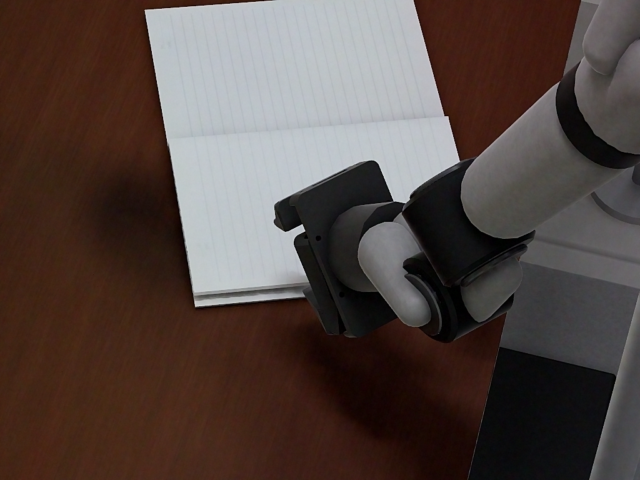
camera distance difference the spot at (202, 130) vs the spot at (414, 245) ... 0.9 feet.
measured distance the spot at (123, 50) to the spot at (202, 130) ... 0.3 feet.
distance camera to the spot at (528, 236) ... 4.8 feet.
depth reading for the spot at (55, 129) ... 5.9 feet.
